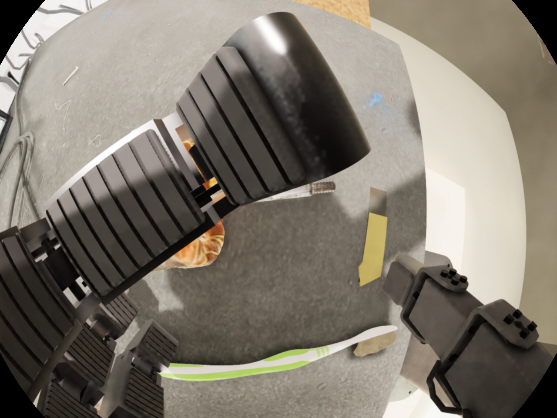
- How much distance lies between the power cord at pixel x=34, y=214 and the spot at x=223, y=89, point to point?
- ~261 mm
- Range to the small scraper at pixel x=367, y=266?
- Looks like 151 mm.
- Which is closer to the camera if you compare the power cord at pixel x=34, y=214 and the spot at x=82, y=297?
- The spot at x=82, y=297, by the look of it.
